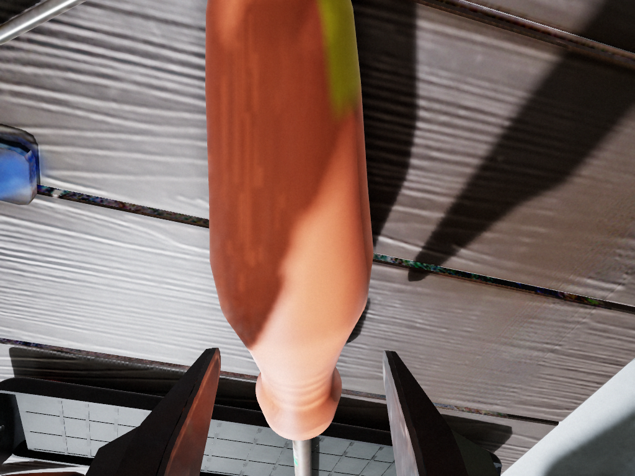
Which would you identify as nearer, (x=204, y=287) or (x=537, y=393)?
(x=204, y=287)

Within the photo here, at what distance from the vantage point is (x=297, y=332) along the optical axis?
0.077 m

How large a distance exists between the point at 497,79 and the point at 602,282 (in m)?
0.066

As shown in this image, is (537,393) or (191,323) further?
(537,393)

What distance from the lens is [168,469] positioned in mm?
71

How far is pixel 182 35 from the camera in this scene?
0.076 meters

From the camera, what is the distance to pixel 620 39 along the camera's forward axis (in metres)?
0.077

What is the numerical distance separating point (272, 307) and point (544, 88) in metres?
0.064

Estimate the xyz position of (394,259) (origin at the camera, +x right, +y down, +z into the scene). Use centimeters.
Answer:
(1.9, 0.5, 11.1)

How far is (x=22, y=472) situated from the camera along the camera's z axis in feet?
0.591

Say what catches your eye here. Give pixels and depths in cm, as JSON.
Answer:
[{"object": "long orange handled screwdriver", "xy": [312, 131], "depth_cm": 5.8}]

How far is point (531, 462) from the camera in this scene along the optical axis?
1.115 feet

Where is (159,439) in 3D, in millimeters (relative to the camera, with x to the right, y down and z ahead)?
(-27, 34, 75)

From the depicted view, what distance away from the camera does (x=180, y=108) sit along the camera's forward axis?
85mm

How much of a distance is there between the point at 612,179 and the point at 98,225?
11.4 centimetres

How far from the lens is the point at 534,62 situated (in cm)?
8.0

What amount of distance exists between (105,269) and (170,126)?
4.5cm

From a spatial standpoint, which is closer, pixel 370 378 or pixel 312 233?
pixel 312 233
